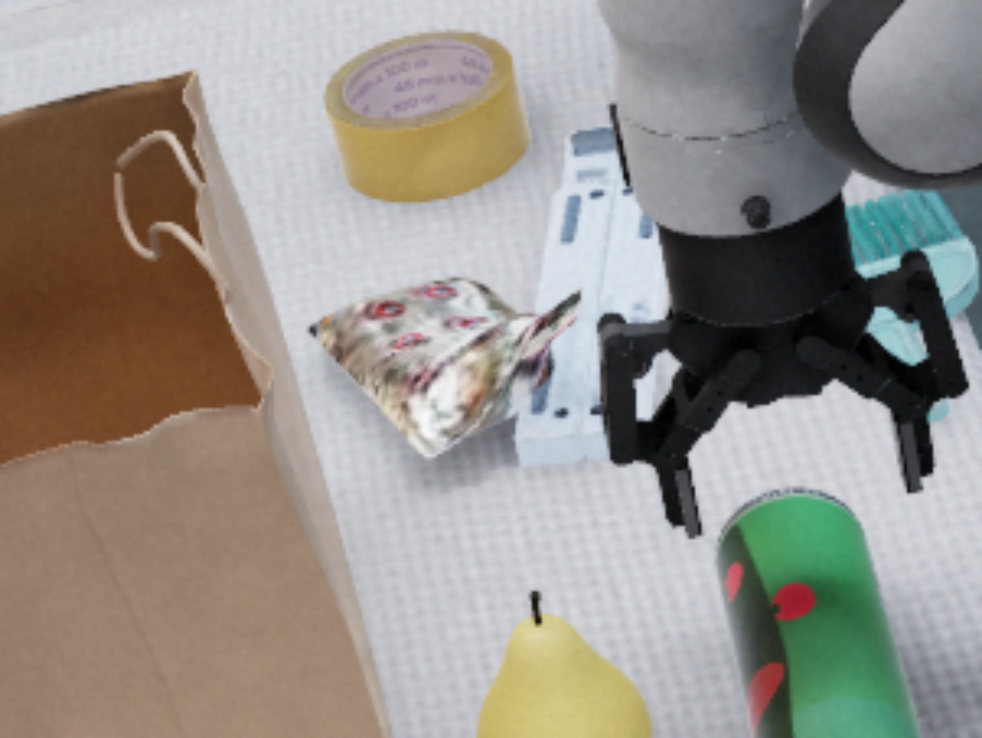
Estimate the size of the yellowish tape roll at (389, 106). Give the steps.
Actual size ≈ 10.0 cm
Edge pixels: (334, 140), (521, 93)
Size in pixels = √((521 − 334)² + (140 − 93)²) = 193 px
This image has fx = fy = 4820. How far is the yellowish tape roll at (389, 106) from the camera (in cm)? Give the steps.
Depth = focal length × actual size / size in pixels = 4820 × 10.0 / 193 = 249.7 cm
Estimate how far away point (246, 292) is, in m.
2.082
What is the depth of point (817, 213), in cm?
188.8
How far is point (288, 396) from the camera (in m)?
2.092
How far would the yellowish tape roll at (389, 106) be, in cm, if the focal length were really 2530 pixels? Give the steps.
Depth = focal length × actual size / size in pixels = 2530 × 10.0 / 193 = 131.1 cm
